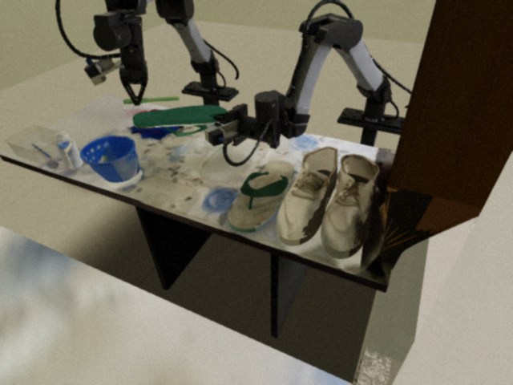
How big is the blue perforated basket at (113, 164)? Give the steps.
True size ~ 12.5 cm
Edge pixels: (88, 163), (137, 155)
Size in pixels = sqrt((137 - 88)**2 + (163 - 155)**2) = 50 px
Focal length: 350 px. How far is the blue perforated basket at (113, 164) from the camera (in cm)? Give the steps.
Distance = focal length * true size / size in pixels = 350 * 12.5 / 50 = 87.5 cm
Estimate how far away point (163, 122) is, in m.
0.94
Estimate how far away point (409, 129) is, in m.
0.47
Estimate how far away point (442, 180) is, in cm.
49.7
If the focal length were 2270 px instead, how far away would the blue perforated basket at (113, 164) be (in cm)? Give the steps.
Distance = focal length * true size / size in pixels = 2270 * 12.5 / 50 = 567.5 cm
